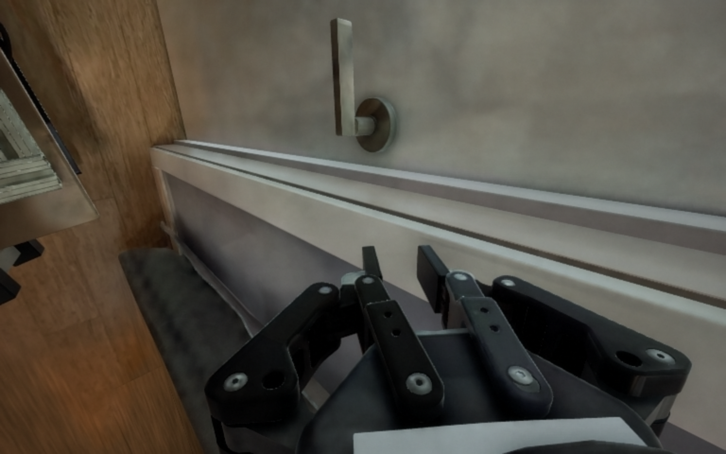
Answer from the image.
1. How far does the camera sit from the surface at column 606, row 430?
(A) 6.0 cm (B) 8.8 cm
A
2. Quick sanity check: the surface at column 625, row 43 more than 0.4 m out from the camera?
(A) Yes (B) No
B
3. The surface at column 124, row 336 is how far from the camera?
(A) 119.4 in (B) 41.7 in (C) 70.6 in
B
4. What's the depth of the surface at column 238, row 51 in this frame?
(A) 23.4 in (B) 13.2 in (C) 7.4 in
A
